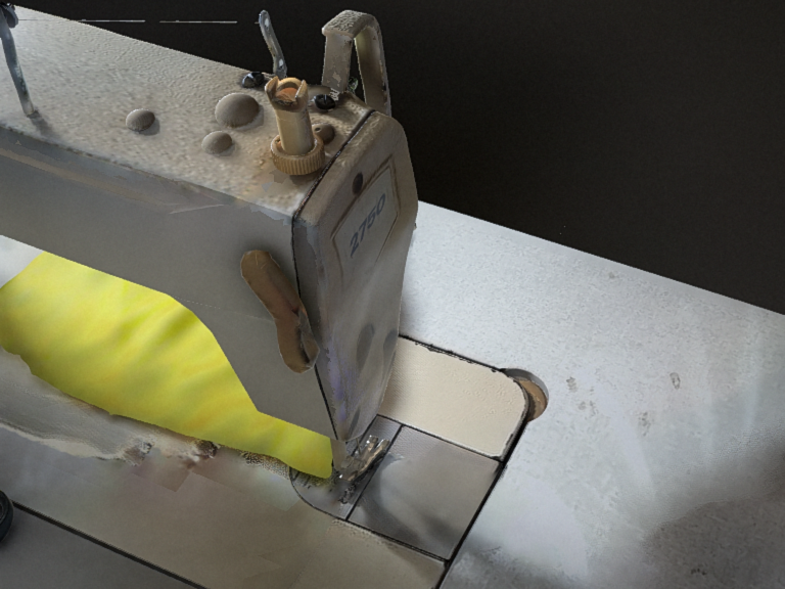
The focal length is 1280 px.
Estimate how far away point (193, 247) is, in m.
0.50
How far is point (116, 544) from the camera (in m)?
0.64
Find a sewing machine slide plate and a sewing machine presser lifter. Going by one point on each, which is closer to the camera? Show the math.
Sewing machine slide plate: at (450, 478), depth ≈ 66.0 cm
Sewing machine presser lifter: at (289, 338), depth ≈ 50.0 cm
Comparison: 50.0 < 66.0
Closer to the camera: sewing machine presser lifter
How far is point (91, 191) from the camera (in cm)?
50.6
